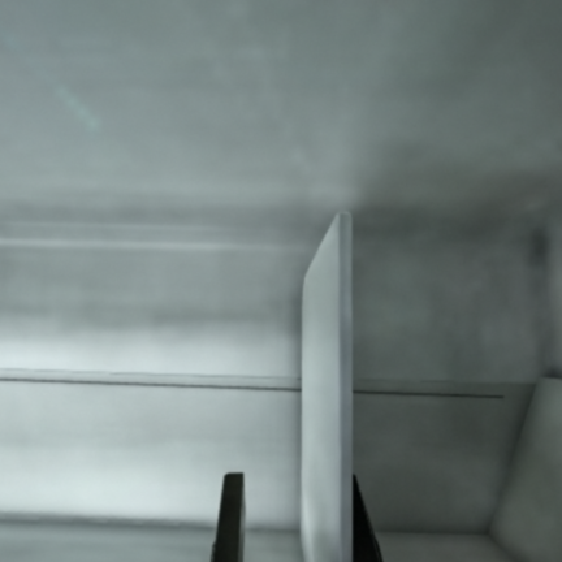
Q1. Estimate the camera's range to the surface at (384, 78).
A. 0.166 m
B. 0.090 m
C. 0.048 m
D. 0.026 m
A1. B. 0.090 m

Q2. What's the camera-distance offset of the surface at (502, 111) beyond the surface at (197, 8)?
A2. 0.029 m

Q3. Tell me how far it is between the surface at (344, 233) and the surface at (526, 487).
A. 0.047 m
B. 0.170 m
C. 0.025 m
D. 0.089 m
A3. B. 0.170 m

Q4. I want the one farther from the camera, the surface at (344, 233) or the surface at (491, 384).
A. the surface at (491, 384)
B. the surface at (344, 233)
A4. A. the surface at (491, 384)

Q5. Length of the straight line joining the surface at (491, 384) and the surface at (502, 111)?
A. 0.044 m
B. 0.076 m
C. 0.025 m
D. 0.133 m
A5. D. 0.133 m

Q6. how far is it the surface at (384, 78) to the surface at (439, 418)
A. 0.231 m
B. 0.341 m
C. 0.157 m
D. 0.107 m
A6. C. 0.157 m

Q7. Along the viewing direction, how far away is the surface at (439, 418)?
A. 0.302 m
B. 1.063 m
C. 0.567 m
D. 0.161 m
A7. D. 0.161 m

